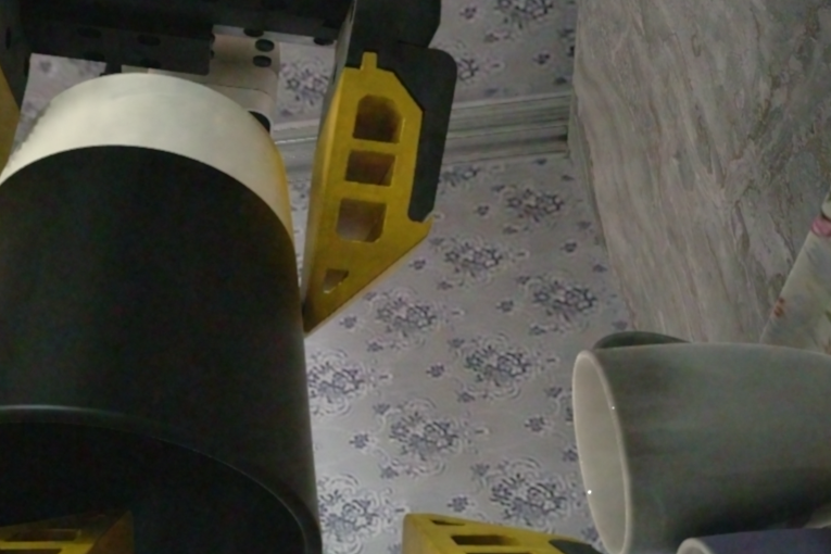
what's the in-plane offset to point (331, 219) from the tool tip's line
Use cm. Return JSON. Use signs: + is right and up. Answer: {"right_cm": 1, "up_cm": 5}
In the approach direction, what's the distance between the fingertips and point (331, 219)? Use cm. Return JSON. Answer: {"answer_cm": 5}
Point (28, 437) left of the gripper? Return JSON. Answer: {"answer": true}
